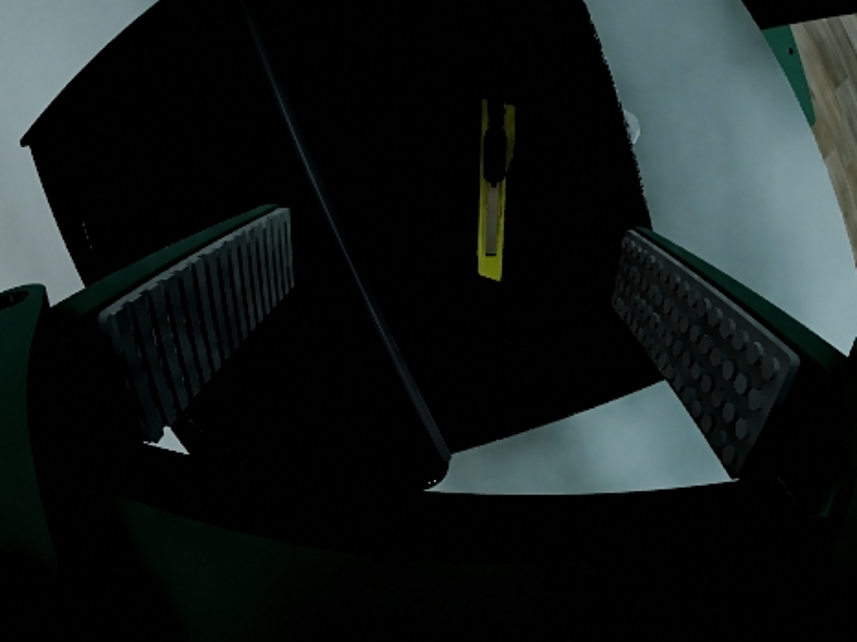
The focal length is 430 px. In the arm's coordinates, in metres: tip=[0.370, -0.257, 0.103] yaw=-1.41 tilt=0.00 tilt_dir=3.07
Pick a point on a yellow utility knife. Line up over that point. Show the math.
Yellow utility knife: pixel (495, 120)
Where the gripper would land: (457, 190)
Gap right in the picture ≈ 0.016 m
Gap up in the picture ≈ 0.037 m
Picture right, in the arm's axes = (cos(yaw), sin(yaw)) = (cos(-1.41), sin(-1.41)) = (0.160, -0.987)
Picture up, in the arm's axes = (-sin(yaw), cos(yaw)) = (0.987, 0.160)
Move = gap right × picture right + gap up × picture up = 0.016 × (0.160, -0.987) + 0.037 × (0.987, 0.160) = (0.039, -0.010) m
New position = tip + move = (0.370, -0.257) + (0.039, -0.010) = (0.409, -0.267) m
Length of the move = √(0.039² + (-0.010)²) = 0.040 m
Lined up already (within 0.02 m)? 0.040 ≥ 0.02, so no
